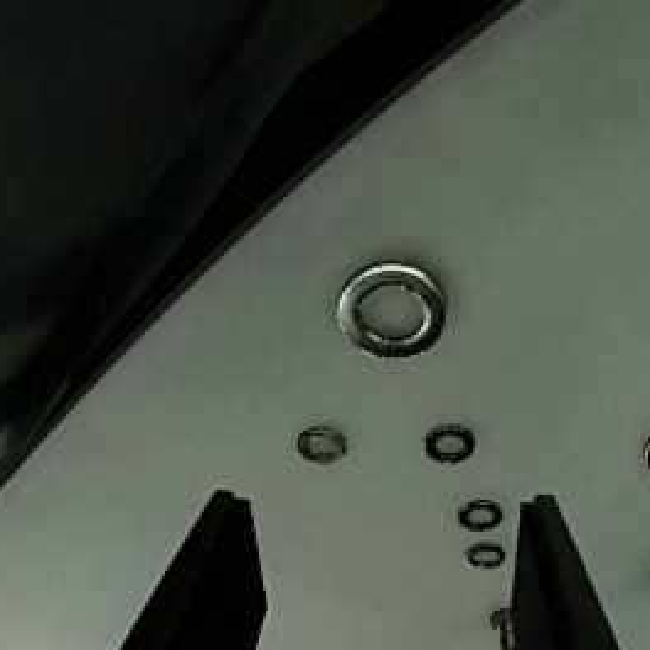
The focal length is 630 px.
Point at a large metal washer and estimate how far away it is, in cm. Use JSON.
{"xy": [437, 323], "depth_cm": 20.5}
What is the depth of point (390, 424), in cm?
23.2
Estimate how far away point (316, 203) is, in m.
0.187
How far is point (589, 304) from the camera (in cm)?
20.5
